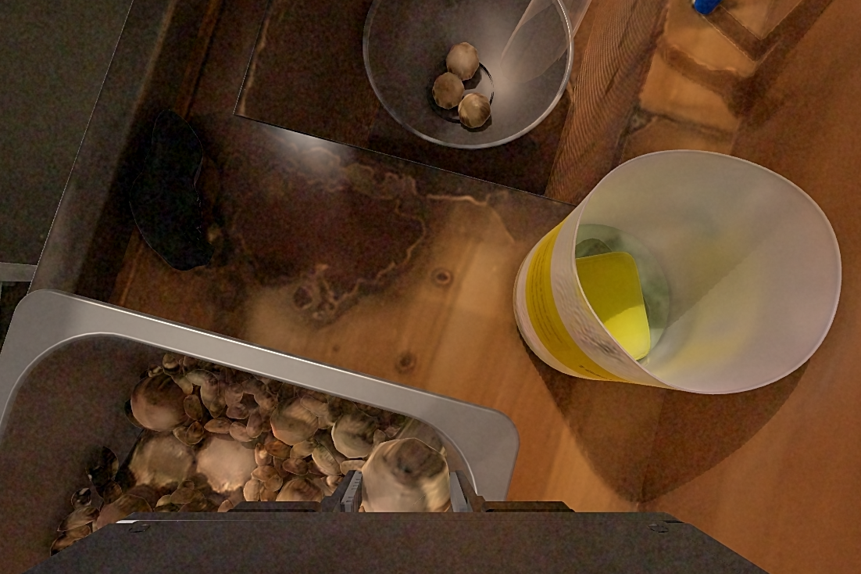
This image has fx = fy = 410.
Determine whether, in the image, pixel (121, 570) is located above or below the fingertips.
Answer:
Pixel (121, 570) appears below the fingertips in the image.
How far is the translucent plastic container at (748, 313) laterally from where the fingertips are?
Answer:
About 24.2 cm to the right.
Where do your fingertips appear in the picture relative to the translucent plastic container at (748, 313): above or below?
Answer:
In the picture, the fingertips are below the translucent plastic container at (748, 313).
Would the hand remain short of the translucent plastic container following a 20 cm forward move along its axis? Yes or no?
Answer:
no
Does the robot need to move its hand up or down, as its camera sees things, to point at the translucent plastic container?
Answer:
Head up to aim at the translucent plastic container.
